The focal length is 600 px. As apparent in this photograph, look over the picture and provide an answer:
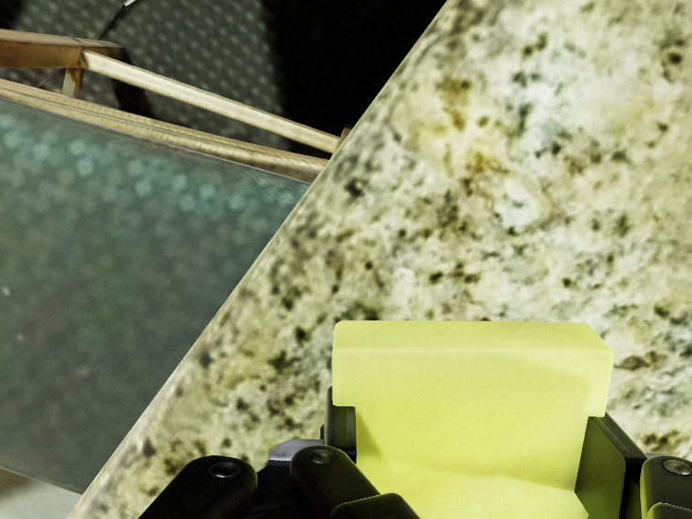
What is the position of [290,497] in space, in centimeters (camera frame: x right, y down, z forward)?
(-1.1, 4.5, 11.3)

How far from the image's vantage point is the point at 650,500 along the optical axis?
0.352ft

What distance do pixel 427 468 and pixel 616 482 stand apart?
4.4 cm

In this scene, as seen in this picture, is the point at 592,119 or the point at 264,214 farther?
the point at 264,214

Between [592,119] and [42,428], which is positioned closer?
[592,119]

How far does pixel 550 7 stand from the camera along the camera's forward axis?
0.586 feet

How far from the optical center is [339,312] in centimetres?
20.9

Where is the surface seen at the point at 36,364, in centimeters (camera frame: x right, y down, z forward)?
(-30.1, 10.2, 57.9)

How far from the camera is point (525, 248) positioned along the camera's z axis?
20.0 centimetres

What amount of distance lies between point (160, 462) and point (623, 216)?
0.190 m

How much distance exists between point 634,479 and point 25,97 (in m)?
0.615

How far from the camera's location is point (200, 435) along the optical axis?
8.89 inches

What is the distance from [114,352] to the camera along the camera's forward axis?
57.3 centimetres

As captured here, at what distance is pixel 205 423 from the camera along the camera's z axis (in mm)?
224

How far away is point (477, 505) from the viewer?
0.155 m

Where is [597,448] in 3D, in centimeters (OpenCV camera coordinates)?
(5.9, 4.4, 14.0)

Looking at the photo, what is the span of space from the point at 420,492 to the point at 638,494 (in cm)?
5.3

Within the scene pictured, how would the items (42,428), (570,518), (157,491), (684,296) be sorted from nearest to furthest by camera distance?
1. (570,518)
2. (684,296)
3. (157,491)
4. (42,428)

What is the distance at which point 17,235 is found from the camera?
548 mm

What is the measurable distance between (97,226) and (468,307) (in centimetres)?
43.6

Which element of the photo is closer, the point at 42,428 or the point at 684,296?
the point at 684,296

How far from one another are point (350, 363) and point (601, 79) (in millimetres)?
119

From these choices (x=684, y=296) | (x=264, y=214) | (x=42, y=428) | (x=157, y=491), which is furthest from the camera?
(x=42, y=428)
